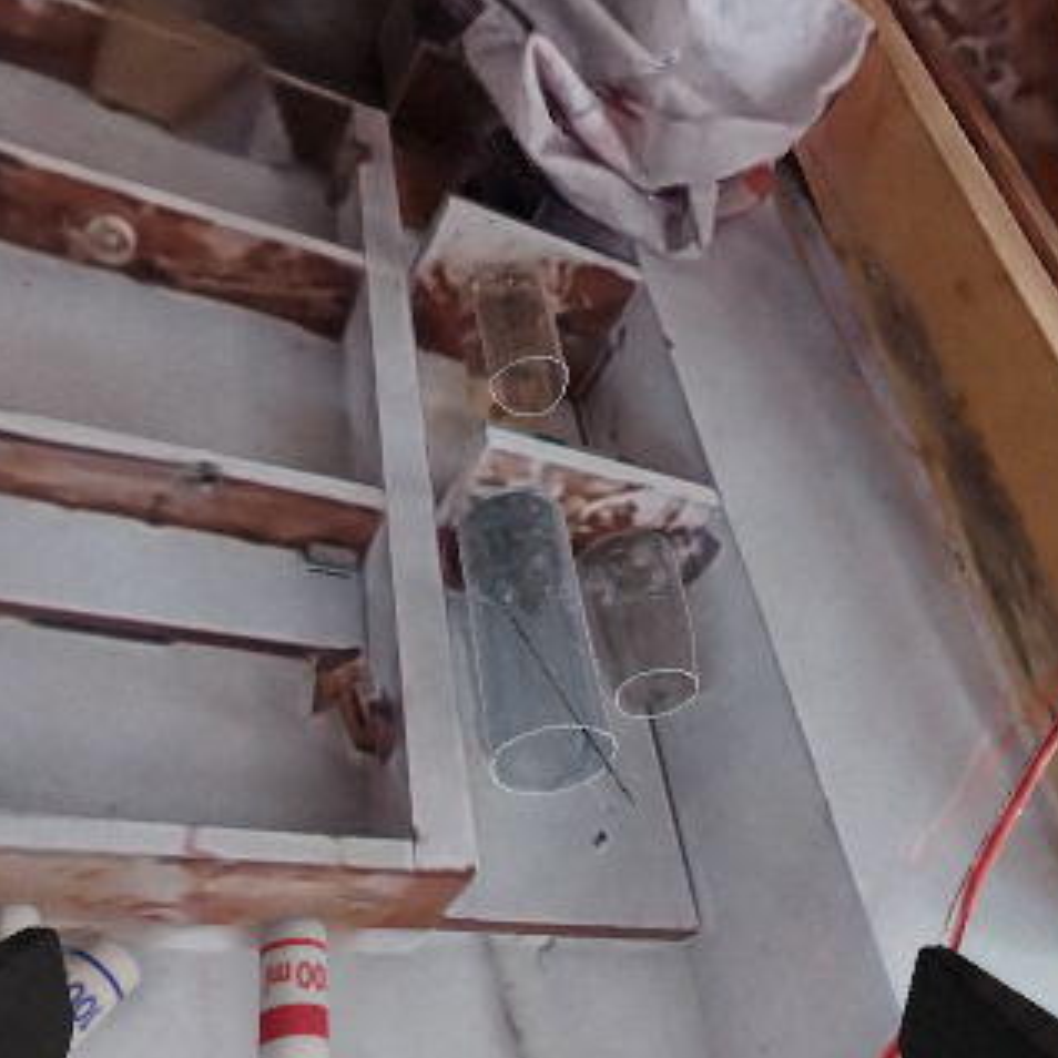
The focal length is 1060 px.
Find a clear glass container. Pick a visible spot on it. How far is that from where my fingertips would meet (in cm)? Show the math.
Where the fingertips would meet: at (493, 984), depth ≈ 11.3 cm
Clear glass container: at (537, 577), depth ≈ 70.7 cm
Forward = object depth - fingertip depth = 70.7 - 11.3 = 59.4 cm
Right of the fingertips ≈ -1.3 cm
Down from the fingertips ≈ -7.4 cm
Distance = sqrt(forward^2 + right^2 + down^2) = sqrt(59.4^2 + (-1.3)^2 + (-7.4)^2) = 59.9 cm
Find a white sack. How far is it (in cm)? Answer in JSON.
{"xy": [653, 51], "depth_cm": 93.9}
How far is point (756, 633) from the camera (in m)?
0.755
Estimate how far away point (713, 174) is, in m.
0.964
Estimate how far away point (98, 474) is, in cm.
69.7
